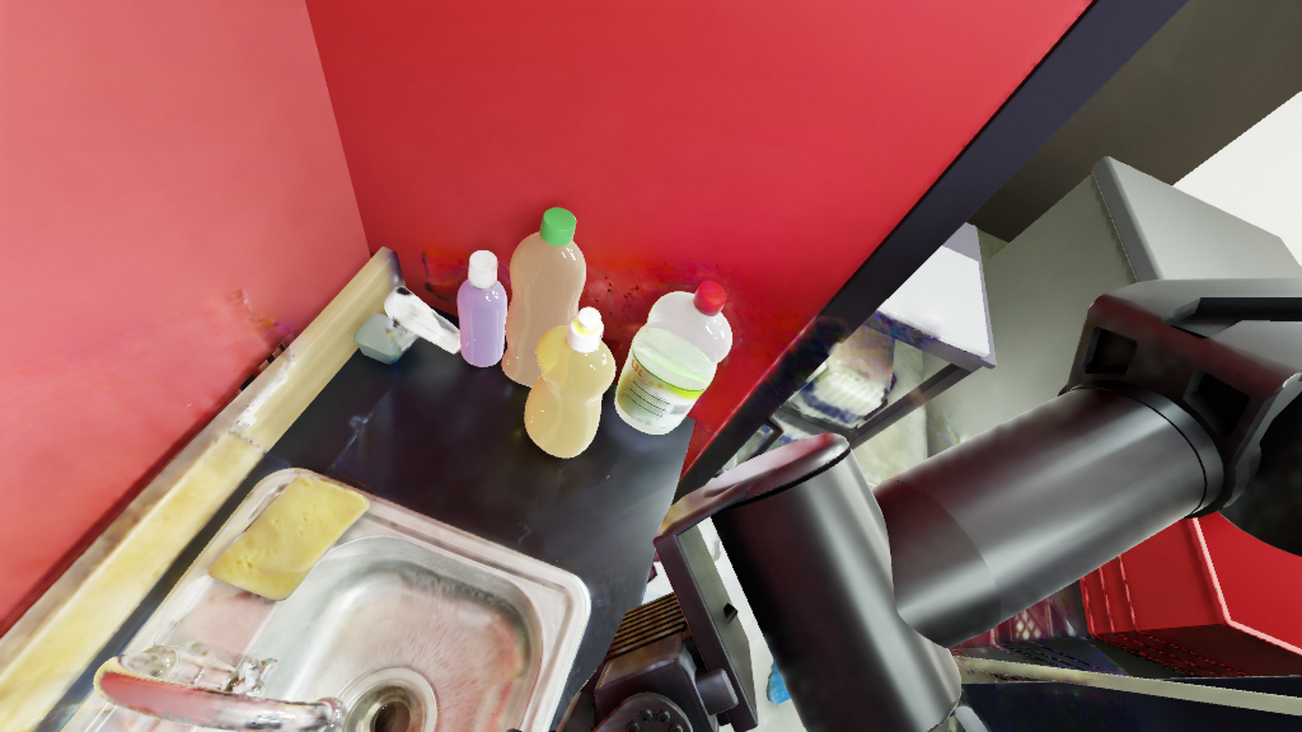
> To pick up the yellow sponge located at (322, 505), how wide is it across in cm? Answer in JSON.
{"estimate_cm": 7.5}
> Of the purple bottle located at (485, 327) and the chrome tap spout located at (193, 705), which sits deeper in the scene? Answer in JSON.
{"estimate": "purple bottle"}
> The yellow dish soap bottle located at (581, 383) from the chrome tap spout located at (193, 705), distance in cm? Answer in JSON.
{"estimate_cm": 32.9}
> Guess how far the yellow dish soap bottle located at (581, 383) is from the lens. Give it in cm. Answer in JSON.
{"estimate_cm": 49.5}
> How far away does the yellow sponge located at (322, 505) sit from the point where this was shot in cm? Answer in JSON.
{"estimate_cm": 52.2}
